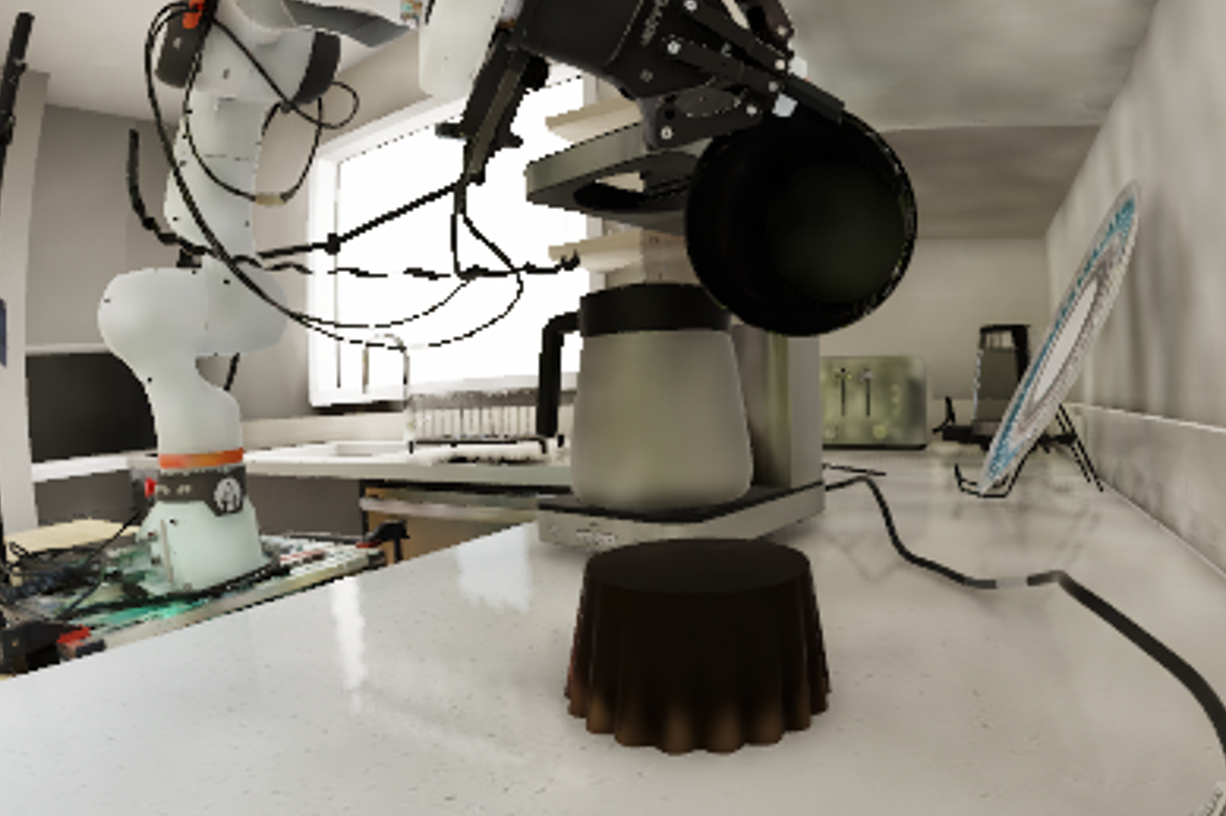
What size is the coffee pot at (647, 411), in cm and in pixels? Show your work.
Physical size ≈ 17.2 cm
Edges: (630, 286), (650, 510)
Size in the image = √((650 − 630)² + (510 − 286)²) = 225 px
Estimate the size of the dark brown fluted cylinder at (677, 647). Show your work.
Physical size ≈ 10.4 cm
Edges: (570, 647), (825, 647)
Size in the image = 825 − 570 = 255 px
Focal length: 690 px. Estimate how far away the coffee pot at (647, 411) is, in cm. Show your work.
Distance = focal length × physical size ÷ size in the image = 690 × 17.2 ÷ 225 = 52.7 cm
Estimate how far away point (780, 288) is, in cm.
46.2
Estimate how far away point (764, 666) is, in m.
0.241
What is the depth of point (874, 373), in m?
1.322
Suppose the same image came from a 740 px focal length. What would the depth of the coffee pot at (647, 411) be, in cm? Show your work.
Distance = focal length × physical size ÷ size in the image = 740 × 17.2 ÷ 225 = 56.6 cm
